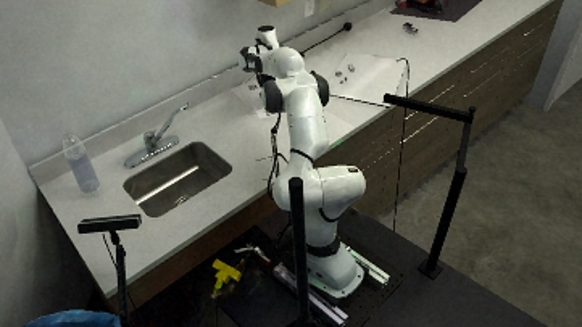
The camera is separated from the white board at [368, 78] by 2.14 metres.
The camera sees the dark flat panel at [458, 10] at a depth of 2.64 metres.
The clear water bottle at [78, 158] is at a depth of 1.47 metres.
